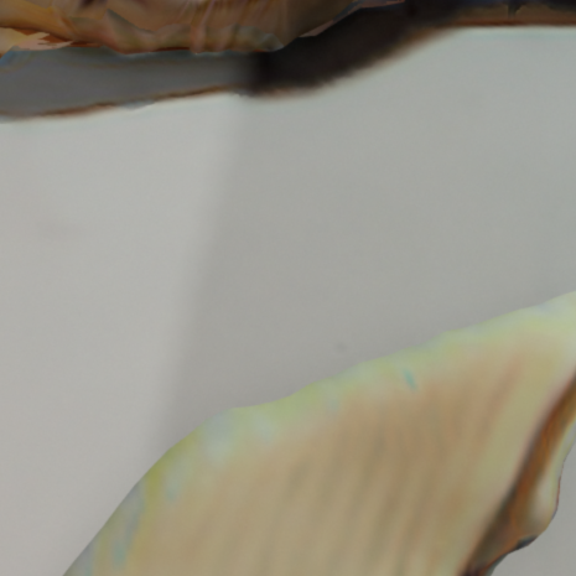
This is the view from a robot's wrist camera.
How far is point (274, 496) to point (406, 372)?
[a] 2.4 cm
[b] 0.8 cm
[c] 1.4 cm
a
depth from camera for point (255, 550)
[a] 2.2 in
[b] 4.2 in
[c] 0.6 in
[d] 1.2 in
b
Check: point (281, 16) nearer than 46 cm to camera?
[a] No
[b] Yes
b
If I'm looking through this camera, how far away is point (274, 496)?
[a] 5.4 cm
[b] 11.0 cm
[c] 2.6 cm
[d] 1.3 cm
b
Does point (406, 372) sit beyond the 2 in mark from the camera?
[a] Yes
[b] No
a
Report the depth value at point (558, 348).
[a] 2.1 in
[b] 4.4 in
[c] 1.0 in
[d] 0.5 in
b
